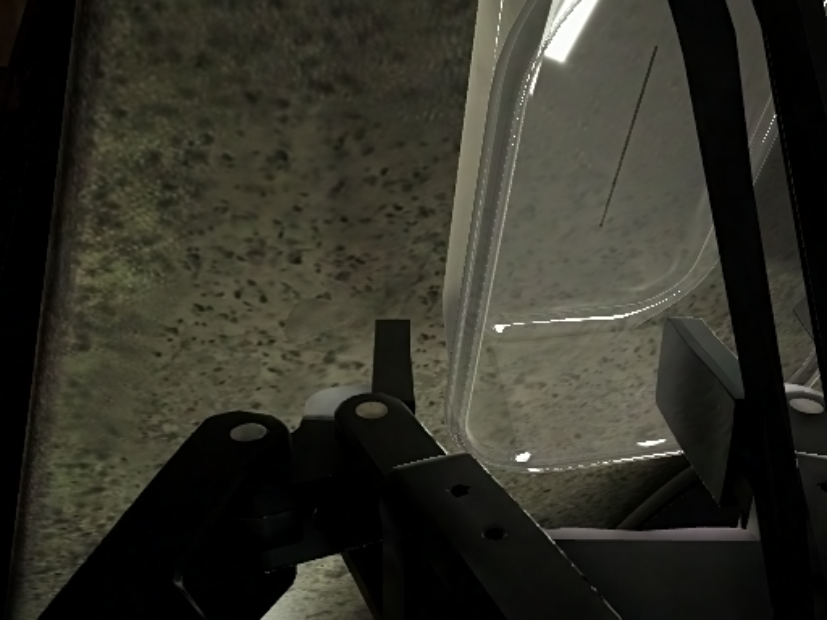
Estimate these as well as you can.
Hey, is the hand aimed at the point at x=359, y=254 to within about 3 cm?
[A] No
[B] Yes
[A] No
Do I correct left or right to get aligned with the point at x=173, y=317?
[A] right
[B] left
[B] left
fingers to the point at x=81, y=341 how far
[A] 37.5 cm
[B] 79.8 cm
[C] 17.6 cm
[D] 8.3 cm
[C] 17.6 cm
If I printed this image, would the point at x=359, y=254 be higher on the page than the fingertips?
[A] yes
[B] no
[A] yes
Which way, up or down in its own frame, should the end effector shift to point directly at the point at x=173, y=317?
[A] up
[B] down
[B] down
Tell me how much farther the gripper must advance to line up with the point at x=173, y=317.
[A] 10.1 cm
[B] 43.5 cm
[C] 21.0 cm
[A] 10.1 cm
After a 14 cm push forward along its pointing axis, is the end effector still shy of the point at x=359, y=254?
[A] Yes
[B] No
[B] No
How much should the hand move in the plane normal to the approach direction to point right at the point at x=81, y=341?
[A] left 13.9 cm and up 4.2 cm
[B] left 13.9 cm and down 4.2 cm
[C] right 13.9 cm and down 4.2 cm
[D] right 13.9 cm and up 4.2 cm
[B] left 13.9 cm and down 4.2 cm
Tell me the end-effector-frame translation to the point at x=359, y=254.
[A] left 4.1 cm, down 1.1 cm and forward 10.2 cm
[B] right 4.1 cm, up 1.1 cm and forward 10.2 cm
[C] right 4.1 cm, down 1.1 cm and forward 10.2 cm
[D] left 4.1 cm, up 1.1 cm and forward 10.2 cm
[A] left 4.1 cm, down 1.1 cm and forward 10.2 cm
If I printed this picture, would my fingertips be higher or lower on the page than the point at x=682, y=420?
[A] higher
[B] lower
[A] higher
